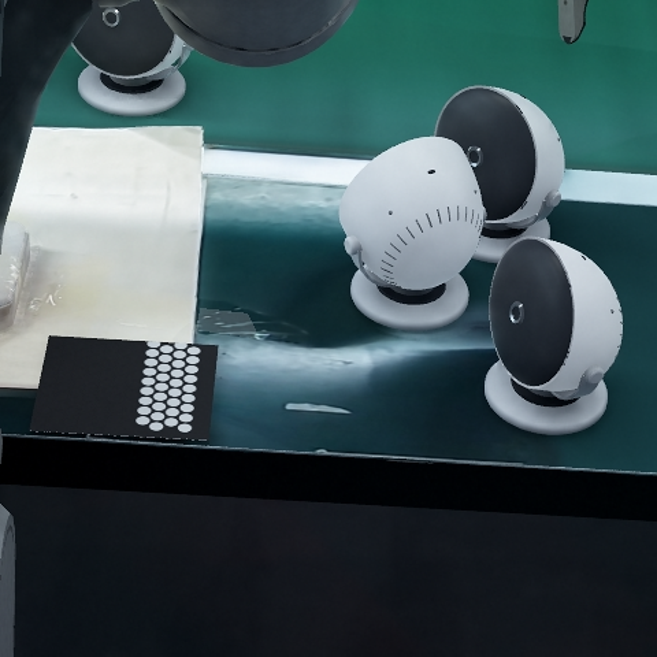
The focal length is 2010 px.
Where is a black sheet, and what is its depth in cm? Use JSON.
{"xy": [134, 390], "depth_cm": 151.8}
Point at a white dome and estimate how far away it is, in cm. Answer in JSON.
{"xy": [408, 248], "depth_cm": 156.4}
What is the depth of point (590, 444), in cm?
153.6
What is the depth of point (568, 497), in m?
1.531
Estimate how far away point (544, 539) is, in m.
2.545
